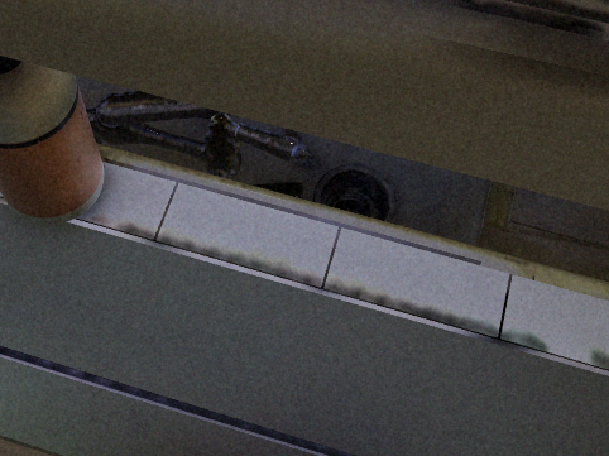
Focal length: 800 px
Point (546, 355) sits 48.7 centimetres from the camera.
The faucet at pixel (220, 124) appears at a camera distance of 63.8 centimetres.
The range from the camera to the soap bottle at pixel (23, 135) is 40.9 centimetres.
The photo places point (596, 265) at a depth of 81.6 centimetres.
